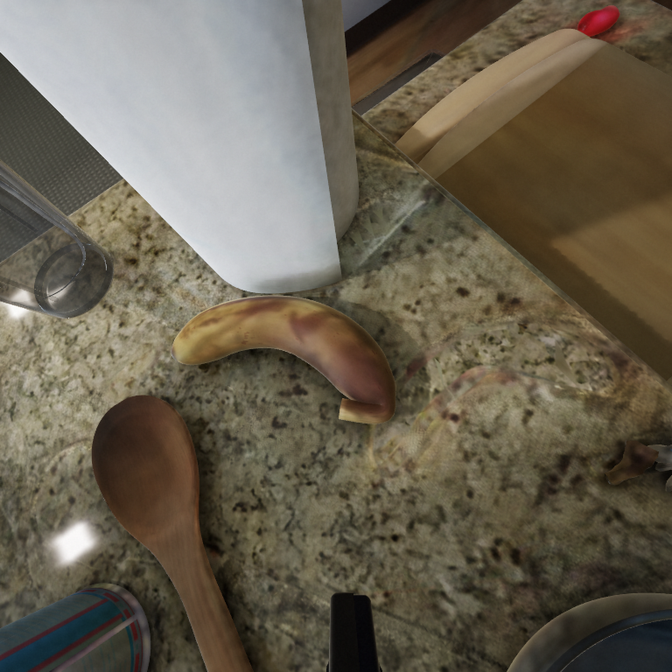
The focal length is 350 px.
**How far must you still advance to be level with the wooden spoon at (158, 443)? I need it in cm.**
approx. 13.9 centimeters

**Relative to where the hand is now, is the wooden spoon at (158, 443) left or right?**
left

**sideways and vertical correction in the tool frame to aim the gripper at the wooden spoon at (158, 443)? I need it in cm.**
12.4 centimeters left, 1.4 centimeters up

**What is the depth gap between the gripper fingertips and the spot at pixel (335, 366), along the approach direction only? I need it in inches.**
approx. 4.6 inches

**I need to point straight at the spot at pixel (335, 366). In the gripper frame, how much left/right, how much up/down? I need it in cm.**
0.4 centimeters left, 6.7 centimeters up

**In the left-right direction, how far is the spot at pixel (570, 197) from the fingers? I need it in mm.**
233 millimeters right

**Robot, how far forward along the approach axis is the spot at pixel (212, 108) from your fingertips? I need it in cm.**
approx. 2.0 centimeters

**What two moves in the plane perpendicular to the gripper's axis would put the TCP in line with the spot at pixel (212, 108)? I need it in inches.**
1.9 inches left, 6.4 inches up

